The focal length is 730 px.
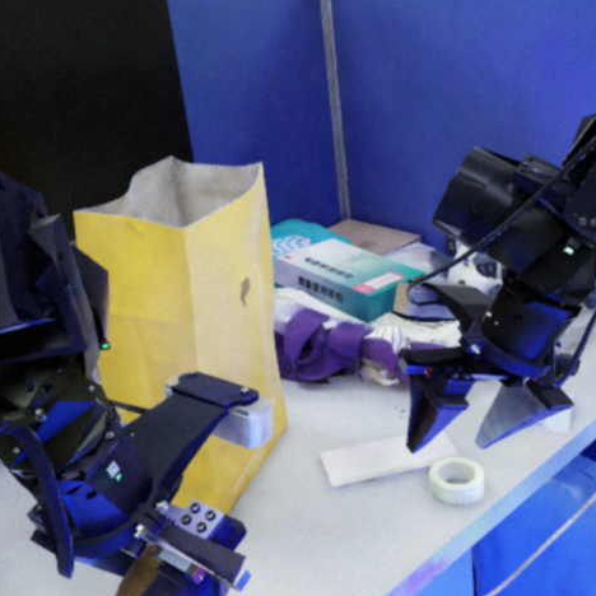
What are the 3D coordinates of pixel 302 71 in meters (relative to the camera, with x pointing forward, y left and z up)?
(1.121, -0.007, 0.348)

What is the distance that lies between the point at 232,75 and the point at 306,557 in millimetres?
705

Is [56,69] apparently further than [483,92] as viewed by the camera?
No

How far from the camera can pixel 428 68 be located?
3.316ft

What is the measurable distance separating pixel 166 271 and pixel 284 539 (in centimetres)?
24.4

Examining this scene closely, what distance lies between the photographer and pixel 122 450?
365 millimetres

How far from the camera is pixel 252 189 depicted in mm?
566

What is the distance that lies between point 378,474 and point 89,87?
49.4 centimetres

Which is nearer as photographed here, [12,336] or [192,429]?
[12,336]

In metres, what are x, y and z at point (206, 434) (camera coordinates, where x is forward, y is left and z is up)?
(0.408, 0.050, -0.076)

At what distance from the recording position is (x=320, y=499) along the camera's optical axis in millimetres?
639

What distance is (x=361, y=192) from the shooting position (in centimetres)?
120.7

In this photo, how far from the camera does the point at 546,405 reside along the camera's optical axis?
1.762 ft

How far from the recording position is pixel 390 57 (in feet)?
3.47

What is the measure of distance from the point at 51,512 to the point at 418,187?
0.87 metres

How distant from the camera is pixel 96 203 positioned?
810 millimetres

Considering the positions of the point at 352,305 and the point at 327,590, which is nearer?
the point at 327,590
